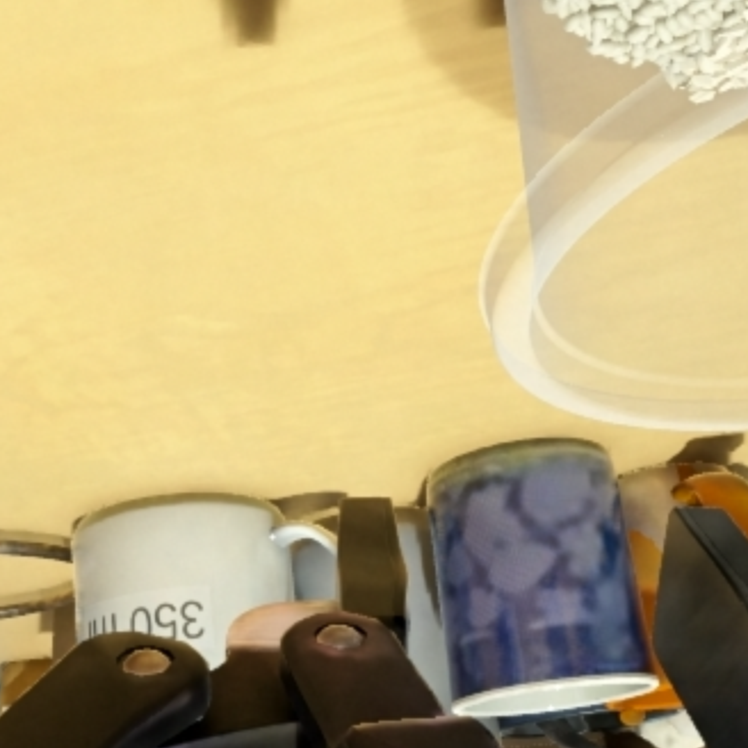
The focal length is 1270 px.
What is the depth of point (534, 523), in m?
0.469
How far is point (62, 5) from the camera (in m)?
0.224
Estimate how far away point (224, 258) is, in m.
0.320
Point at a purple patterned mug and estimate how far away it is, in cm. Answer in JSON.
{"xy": [527, 587], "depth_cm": 46.2}
